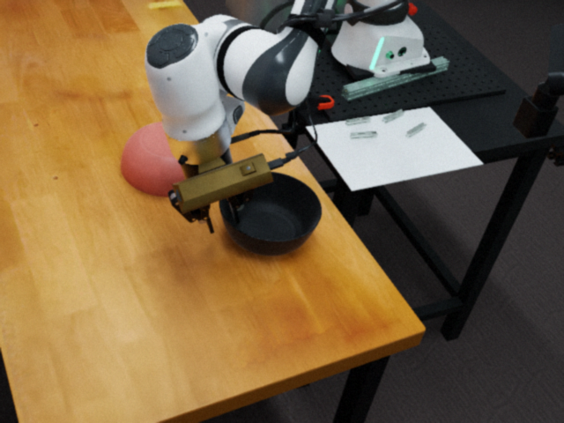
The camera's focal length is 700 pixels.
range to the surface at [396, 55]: 1.5m
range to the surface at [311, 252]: 1.2m
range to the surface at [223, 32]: 0.9m
